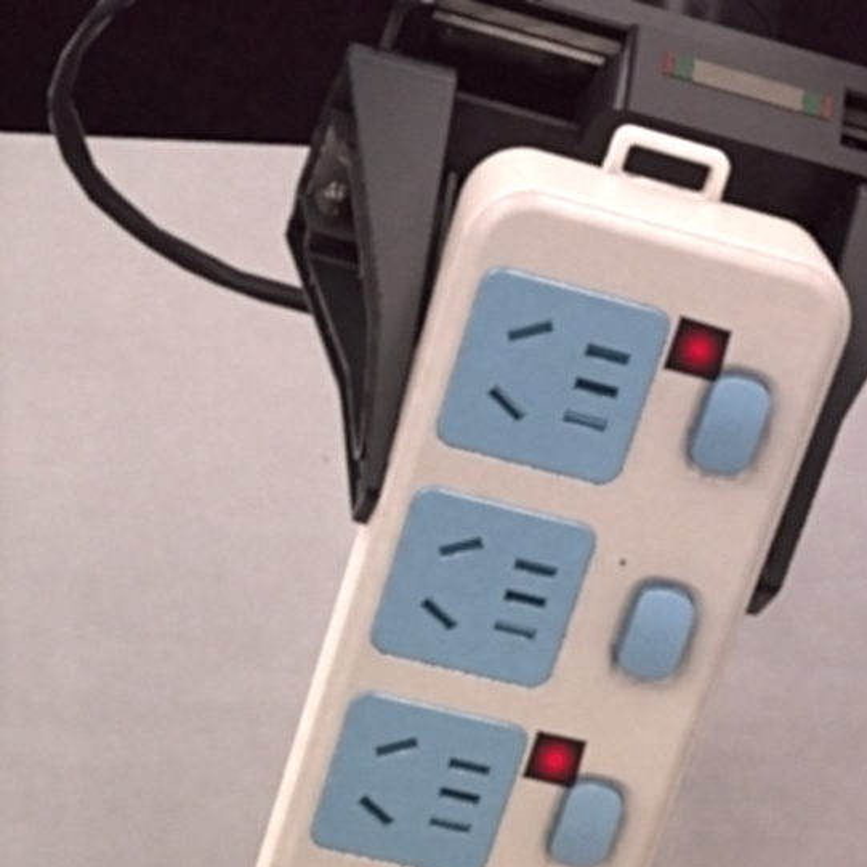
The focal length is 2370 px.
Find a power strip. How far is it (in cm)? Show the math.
Pixel: (625, 403)
Edge pixels: (357, 532), (732, 646)
Size in the image = sqrt((732 - 357)^2 + (646 - 532)^2) = 392 px
Physical size: about 7.2 cm
Depth = focal length * physical size / size in the image = 2370 * 7.2 / 392 = 43.5 cm
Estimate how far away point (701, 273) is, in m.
0.409
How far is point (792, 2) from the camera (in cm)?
163.7
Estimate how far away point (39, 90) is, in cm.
170.5
